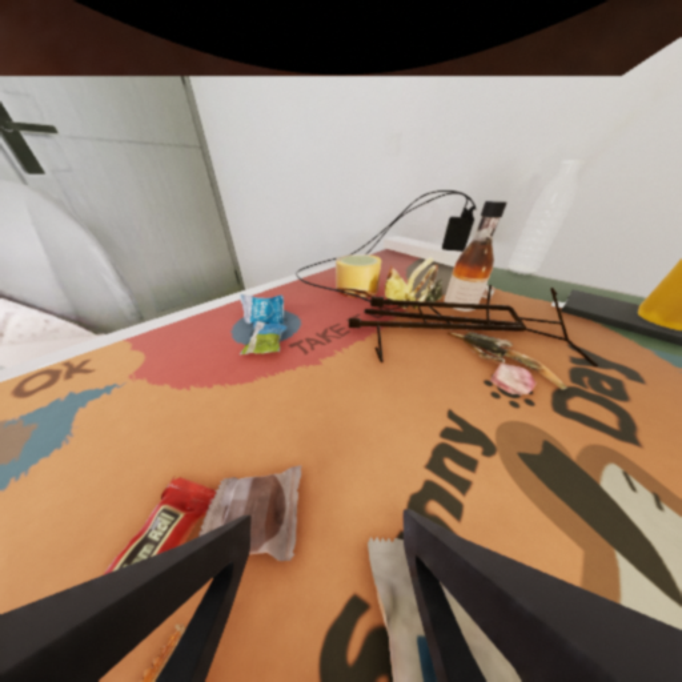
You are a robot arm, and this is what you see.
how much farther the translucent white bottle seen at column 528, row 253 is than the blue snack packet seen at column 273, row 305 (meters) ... 0.14
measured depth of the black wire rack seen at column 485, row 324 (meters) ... 0.30
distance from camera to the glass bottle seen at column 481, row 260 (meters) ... 0.30
